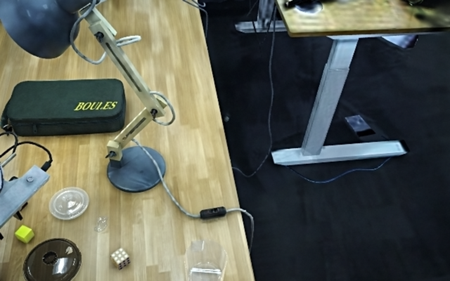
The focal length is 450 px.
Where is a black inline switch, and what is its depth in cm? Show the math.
Pixel: (219, 213)
Edges: (200, 215), (226, 211)
Apparent span = √((226 − 200)² + (215 − 211)²) = 26 px
Real span ≈ 6.3 cm
Depth = focal length × real span / apparent span = 450 × 6.3 / 26 = 109.0 cm
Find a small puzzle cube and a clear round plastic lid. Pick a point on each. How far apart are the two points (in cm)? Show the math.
Small puzzle cube: at (121, 256), depth ≈ 97.1 cm
Clear round plastic lid: at (69, 205), depth ≈ 106.3 cm
Offset across the image ≈ 17.5 cm
Depth offset = 106.3 − 97.1 = 9.2 cm
Straight-line distance = √(offset across the image² + depth offset²) = √(17.5² + 9.2²) = 19.8 cm
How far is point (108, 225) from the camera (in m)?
1.054
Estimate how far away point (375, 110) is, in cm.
244.3
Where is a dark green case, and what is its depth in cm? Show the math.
Pixel: (93, 98)
Edges: (4, 109), (125, 106)
Apparent span = √((125 − 4)² + (109 − 106)²) = 121 px
Real span ≈ 31.9 cm
Depth = focal length × real span / apparent span = 450 × 31.9 / 121 = 118.6 cm
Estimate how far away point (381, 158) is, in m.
2.216
